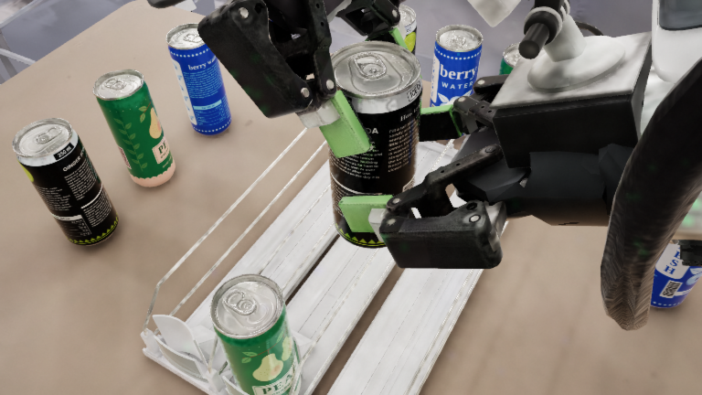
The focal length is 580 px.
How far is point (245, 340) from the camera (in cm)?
38.9
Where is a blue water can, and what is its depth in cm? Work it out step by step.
Position in the image: (201, 92)
Edge pixels: (183, 23), (217, 134)
Apparent size = sqrt((217 - 183)^2 + (134 - 23)^2) = 116 px
Physical size: about 13.7 cm
Depth = focal length * physical size / apparent size = 580 * 13.7 / 116 = 68.5 cm
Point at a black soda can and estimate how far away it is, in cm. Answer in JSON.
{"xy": [40, 159], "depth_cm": 52.4}
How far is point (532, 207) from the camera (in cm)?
28.5
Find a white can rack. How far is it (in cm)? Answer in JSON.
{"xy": [180, 340], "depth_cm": 50.5}
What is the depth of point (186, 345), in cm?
50.8
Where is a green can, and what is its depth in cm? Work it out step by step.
Position in the image: (259, 340)
Edge pixels: (220, 344), (290, 328)
Apparent size = sqrt((290 - 220)^2 + (344 - 328)^2) = 72 px
Physical size: about 5.1 cm
Depth = focal length * physical size / apparent size = 580 * 5.1 / 72 = 41.1 cm
